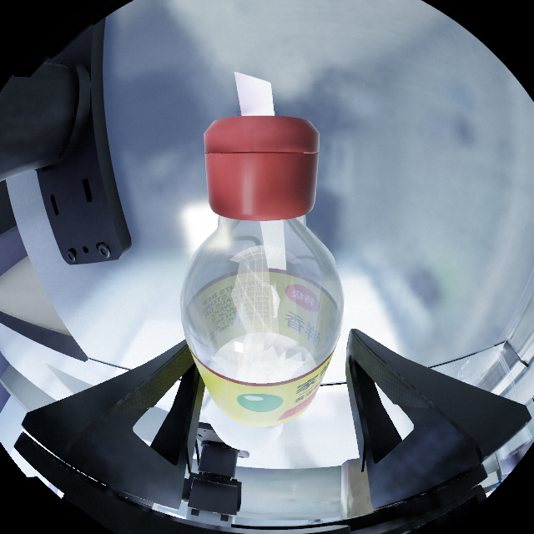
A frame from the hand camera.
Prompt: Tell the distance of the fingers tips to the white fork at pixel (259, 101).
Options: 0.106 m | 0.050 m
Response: 0.106 m

